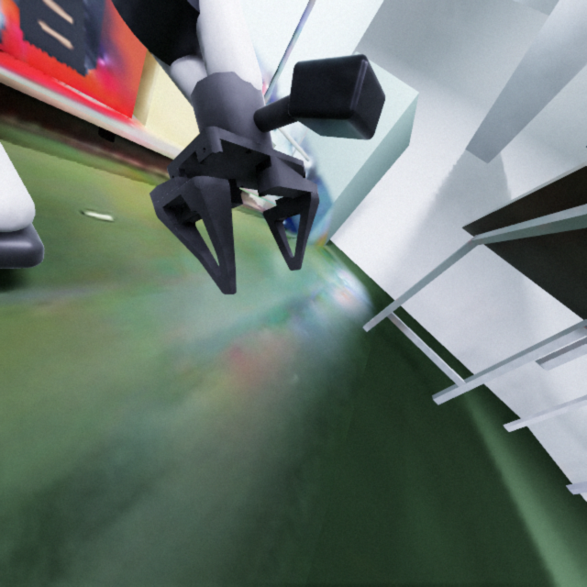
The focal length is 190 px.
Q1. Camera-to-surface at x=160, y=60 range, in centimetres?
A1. 13.8cm

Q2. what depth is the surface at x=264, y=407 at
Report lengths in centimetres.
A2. 50.3cm

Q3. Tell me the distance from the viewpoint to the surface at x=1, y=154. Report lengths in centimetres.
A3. 32.9cm

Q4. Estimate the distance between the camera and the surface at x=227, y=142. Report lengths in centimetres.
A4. 12.0cm

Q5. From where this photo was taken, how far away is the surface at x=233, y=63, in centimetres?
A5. 12.9cm

